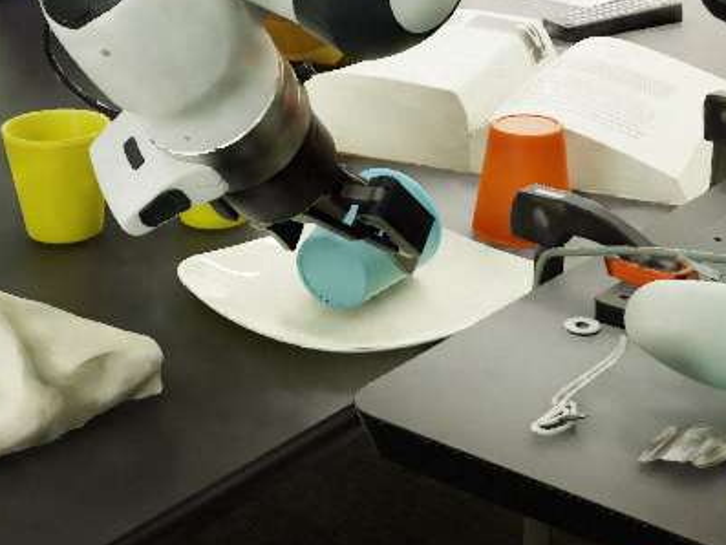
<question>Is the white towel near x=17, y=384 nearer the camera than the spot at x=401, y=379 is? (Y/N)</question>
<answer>N</answer>
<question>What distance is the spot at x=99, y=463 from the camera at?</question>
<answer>~91.3 centimeters</answer>
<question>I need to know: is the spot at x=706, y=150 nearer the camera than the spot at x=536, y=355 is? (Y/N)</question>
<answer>N</answer>
